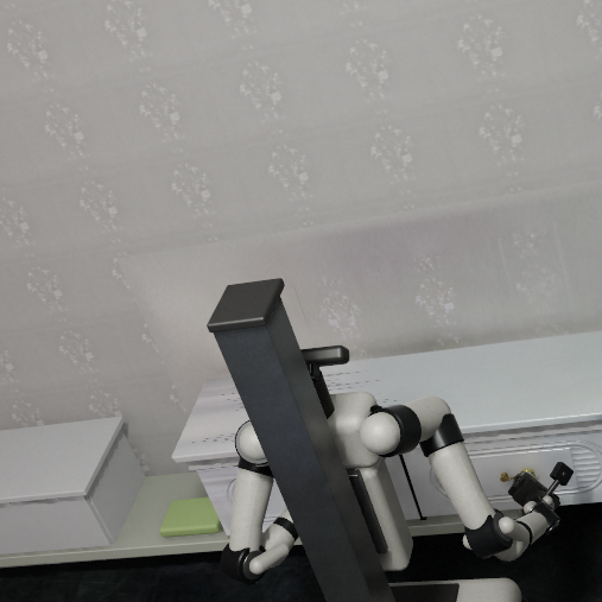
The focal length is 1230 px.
deeper object, point (600, 583) vs point (518, 543)	point (600, 583)
depth at point (257, 552)	8 feet
point (54, 594) observed depth	12 feet
viewer distance to point (309, 429)	7 feet
point (367, 474) depth value	8 feet
viewer distance to point (442, 492)	10 feet
